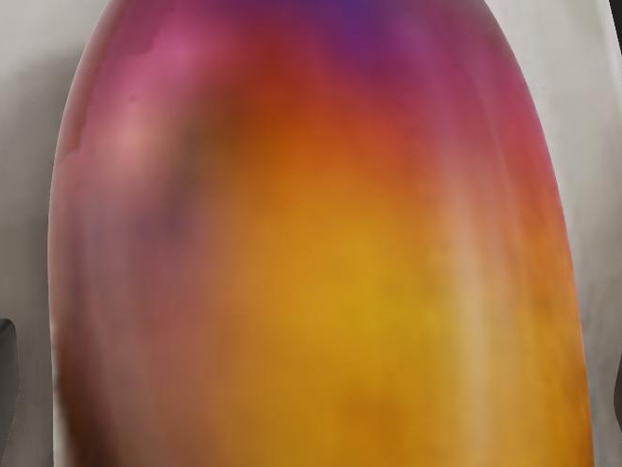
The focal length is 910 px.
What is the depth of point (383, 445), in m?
0.082
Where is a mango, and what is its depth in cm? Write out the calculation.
Position in the image: (263, 69)
Endpoints: (49, 308), (577, 297)
Size in pixels = sqrt((577 - 49)**2 + (308 - 297)**2) = 528 px
True size ~ 5.5 cm
Distance from the camera = focal length * true size / size in pixels = 910 * 5.5 / 528 = 9.5 cm
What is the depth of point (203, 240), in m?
0.090
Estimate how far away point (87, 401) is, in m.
0.090
